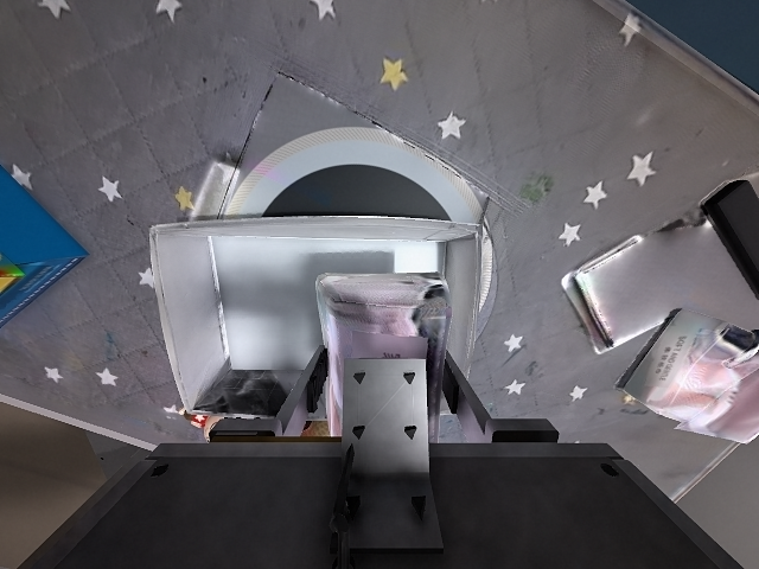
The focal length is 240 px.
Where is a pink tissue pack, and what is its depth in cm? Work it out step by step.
Location: (706, 392)
Edges: (684, 430), (717, 318)
Size in the image = sqrt((717 - 684)^2 + (430 - 318)^2) = 117 px
Physical size ≈ 13.4 cm
Distance from the camera = focal length * physical size / size in the image = 240 * 13.4 / 117 = 27.5 cm
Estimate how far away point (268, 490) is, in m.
0.072
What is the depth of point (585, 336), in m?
0.308
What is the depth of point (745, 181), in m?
0.249
